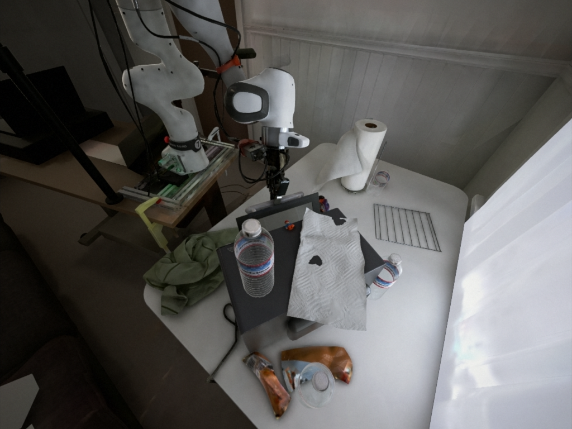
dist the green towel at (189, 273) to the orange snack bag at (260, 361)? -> I'd say 0.297 m.
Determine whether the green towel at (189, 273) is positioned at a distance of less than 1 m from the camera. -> Yes.
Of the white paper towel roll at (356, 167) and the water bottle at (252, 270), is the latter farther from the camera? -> No.
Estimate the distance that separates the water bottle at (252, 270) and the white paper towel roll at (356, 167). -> Looks like 0.691 m.
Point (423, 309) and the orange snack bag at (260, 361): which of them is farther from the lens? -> Point (423, 309) is the more distant one.
